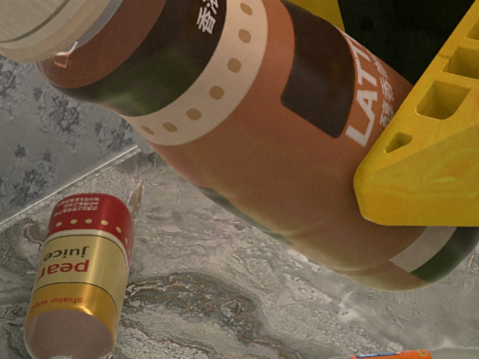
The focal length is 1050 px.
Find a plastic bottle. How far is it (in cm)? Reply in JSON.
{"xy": [70, 301], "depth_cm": 71.9}
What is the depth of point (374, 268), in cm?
28.5
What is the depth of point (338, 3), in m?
0.315
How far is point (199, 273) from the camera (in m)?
0.829
